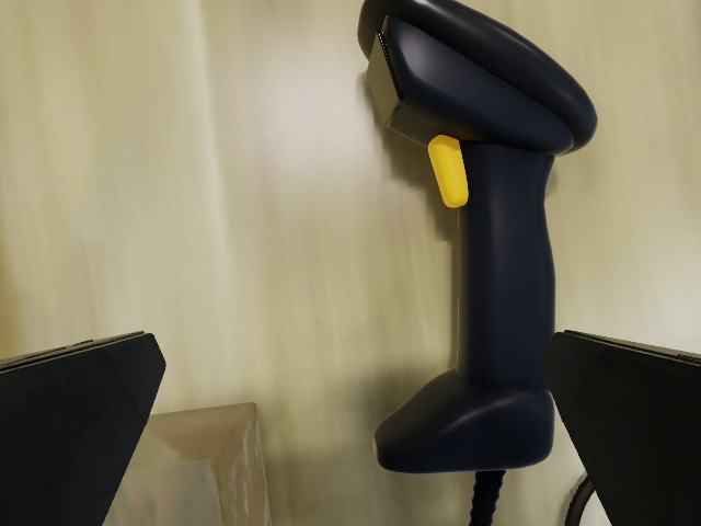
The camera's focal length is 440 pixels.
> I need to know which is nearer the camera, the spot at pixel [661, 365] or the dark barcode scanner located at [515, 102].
The spot at pixel [661, 365]
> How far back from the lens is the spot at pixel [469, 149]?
Around 15.9 cm
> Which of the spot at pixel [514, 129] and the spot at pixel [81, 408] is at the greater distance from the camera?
The spot at pixel [514, 129]
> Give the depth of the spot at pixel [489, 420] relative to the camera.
Around 15.4 cm
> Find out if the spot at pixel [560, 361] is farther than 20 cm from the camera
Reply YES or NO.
NO
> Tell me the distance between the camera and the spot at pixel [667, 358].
Around 6.3 cm
